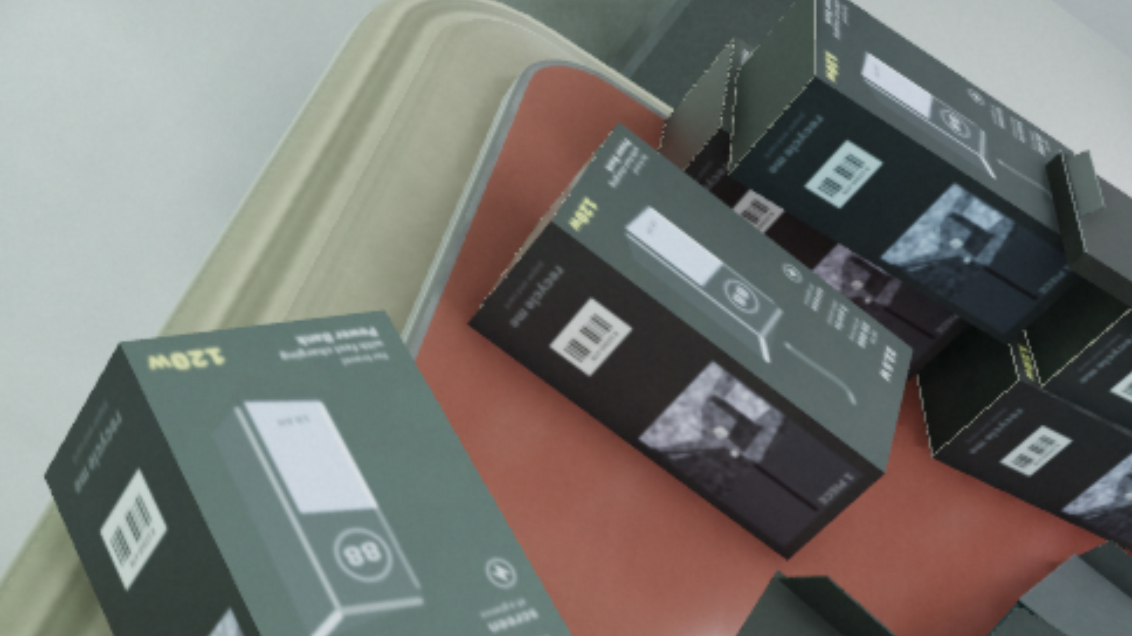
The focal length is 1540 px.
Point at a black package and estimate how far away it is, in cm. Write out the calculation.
Position in the image: (728, 309)
Edges: (540, 221), (881, 476)
Apparent size = √((881 - 540)² + (476 - 221)²) = 426 px
Physical size ≈ 18.1 cm
Distance from the camera = focal length · physical size / apparent size = 1540 · 18.1 / 426 = 65.4 cm
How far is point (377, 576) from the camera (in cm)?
45.9
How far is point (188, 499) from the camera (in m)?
0.44
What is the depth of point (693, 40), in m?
1.59
